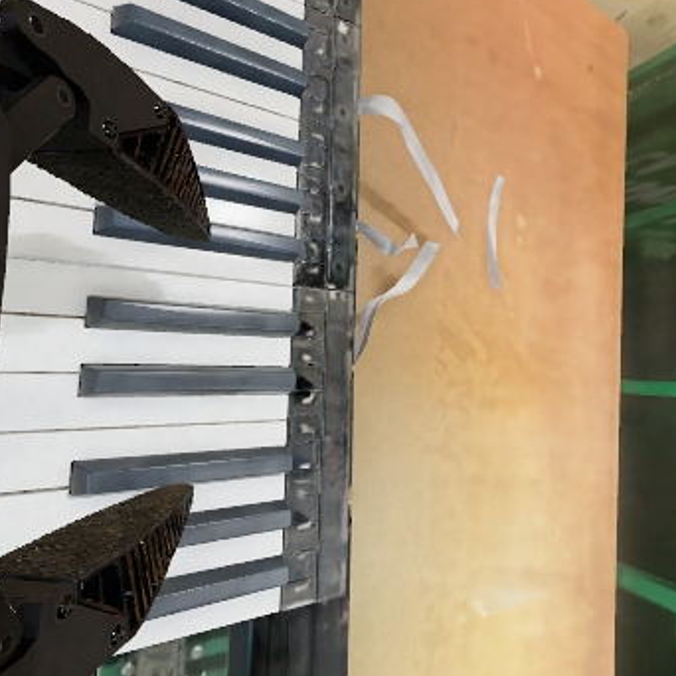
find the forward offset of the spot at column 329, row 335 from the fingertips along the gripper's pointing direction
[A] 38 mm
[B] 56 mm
[B]
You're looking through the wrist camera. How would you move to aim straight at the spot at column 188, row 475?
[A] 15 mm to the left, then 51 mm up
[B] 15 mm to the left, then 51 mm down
[B]
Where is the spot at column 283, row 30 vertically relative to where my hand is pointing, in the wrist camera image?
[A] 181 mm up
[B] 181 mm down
[A]
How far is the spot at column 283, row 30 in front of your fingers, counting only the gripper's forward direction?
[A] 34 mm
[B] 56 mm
[A]
